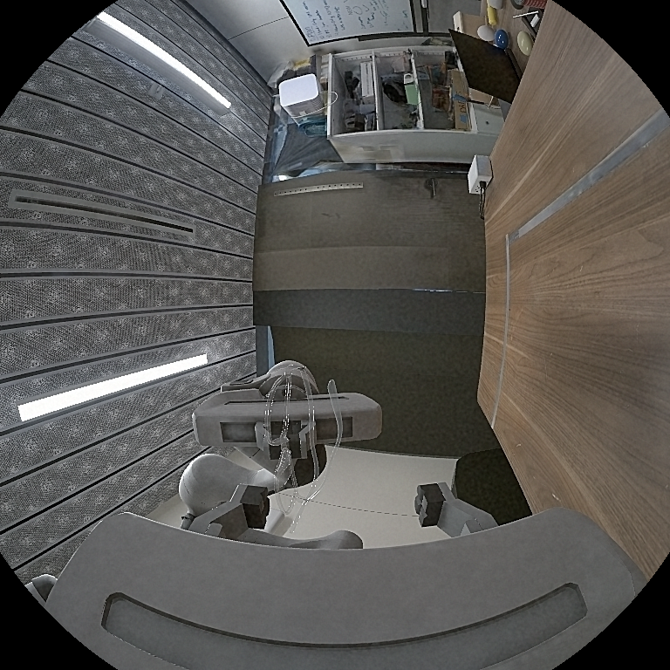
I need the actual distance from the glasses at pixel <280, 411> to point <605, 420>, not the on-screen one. 329 mm.
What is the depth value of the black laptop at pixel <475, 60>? 392 mm.
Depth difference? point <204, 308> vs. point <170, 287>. 307 mm.
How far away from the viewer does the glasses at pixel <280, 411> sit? 210 mm.
